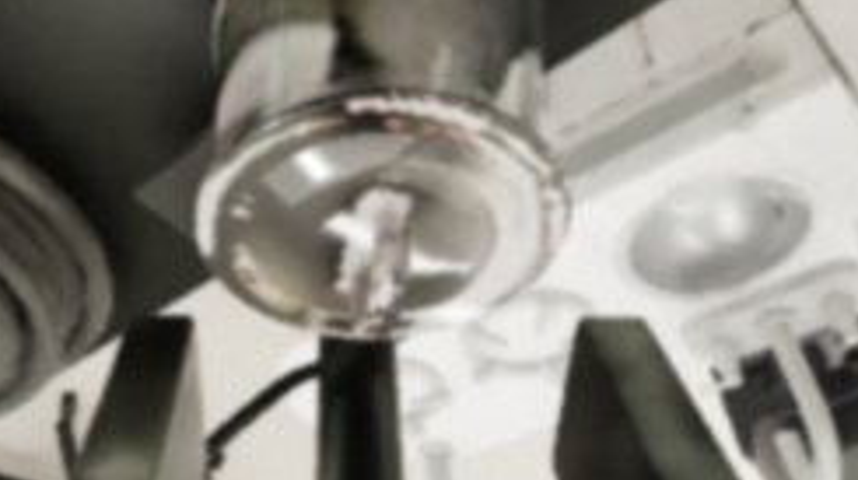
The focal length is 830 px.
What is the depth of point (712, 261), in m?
0.75
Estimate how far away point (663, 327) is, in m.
0.79
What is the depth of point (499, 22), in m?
0.12
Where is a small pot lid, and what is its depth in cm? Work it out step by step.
Location: (414, 208)
Opposite edges: (196, 213), (569, 213)
Apparent size = 569 - 196 = 373 px
Physical size ≈ 5.3 cm
Distance from the camera = focal length × physical size / apparent size = 830 × 5.3 / 373 = 11.8 cm
